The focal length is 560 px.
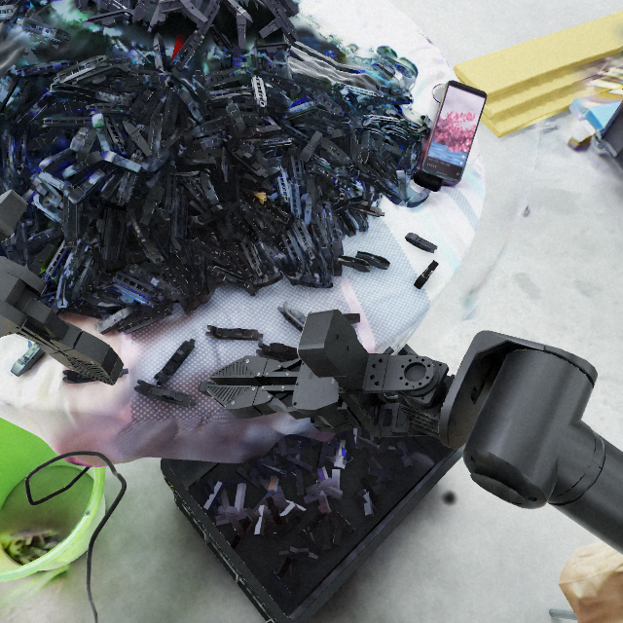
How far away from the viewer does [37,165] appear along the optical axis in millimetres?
731

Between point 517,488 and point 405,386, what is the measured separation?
0.120m

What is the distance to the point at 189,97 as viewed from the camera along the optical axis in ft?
2.396

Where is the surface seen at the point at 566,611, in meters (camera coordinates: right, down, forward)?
(0.594, 0.701, 1.317)

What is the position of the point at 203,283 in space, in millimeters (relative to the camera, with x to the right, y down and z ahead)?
(-153, -39, 803)

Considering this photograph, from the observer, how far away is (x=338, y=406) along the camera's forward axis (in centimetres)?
55.0

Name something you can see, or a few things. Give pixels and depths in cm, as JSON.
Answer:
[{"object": "black cord", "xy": [105, 519], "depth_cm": 62.8}, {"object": "smartphone", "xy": [436, 159], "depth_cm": 95.5}, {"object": "plastic strip", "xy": [127, 293], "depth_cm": 74.1}]

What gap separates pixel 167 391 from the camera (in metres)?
0.702

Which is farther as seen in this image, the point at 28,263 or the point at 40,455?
the point at 40,455

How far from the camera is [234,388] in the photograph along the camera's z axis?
2.093 feet

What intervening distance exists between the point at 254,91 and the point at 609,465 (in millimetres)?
640

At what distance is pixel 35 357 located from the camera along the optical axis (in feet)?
2.337

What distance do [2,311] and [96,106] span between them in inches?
12.94

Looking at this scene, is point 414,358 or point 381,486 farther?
point 381,486

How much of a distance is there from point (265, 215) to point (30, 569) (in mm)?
781

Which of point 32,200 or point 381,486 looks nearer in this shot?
point 32,200

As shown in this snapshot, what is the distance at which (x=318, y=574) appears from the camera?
134.1 centimetres

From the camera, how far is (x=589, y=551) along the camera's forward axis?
102.9 cm
